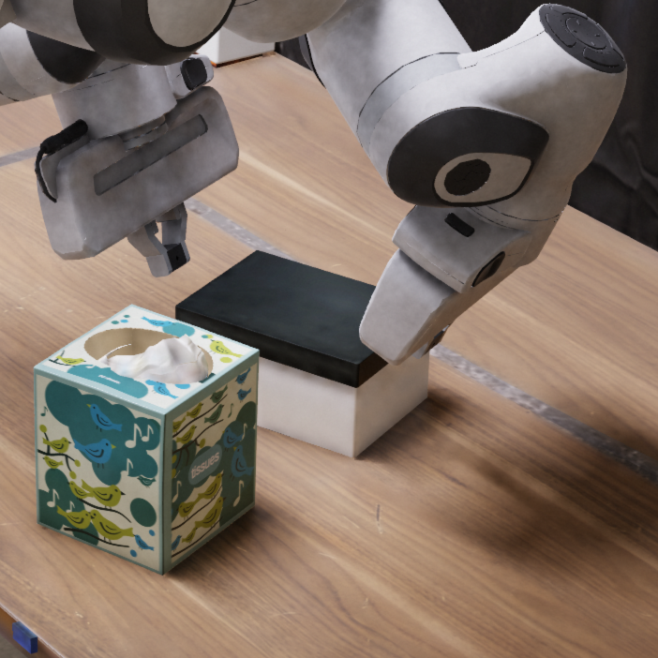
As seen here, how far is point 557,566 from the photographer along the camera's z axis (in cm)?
190.5

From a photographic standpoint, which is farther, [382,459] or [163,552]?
[382,459]

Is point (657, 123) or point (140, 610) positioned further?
point (657, 123)

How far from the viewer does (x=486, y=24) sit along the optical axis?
2.426m

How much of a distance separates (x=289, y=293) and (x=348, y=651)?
14.25 inches

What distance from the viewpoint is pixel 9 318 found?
7.224 ft

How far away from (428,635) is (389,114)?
0.346 m

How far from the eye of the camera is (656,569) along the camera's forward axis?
1905 mm

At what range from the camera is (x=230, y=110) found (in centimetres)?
257.4

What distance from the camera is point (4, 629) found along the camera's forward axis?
1.850m

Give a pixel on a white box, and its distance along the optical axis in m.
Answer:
(306, 412), 2.030 m

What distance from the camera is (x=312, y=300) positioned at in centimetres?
206.8

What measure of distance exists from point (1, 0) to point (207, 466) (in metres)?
0.543

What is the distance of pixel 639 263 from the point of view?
231.6 cm

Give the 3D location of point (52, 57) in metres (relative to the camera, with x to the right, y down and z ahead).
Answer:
(-0.194, -0.190, 1.927)

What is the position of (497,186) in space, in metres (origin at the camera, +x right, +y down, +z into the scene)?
(0.111, -0.093, 1.807)

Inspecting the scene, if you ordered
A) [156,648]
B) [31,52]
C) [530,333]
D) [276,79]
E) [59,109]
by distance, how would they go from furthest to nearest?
[276,79]
[530,333]
[59,109]
[31,52]
[156,648]

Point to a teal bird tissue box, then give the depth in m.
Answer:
[129, 466], 1.854 m

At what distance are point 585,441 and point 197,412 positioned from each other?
34.6cm
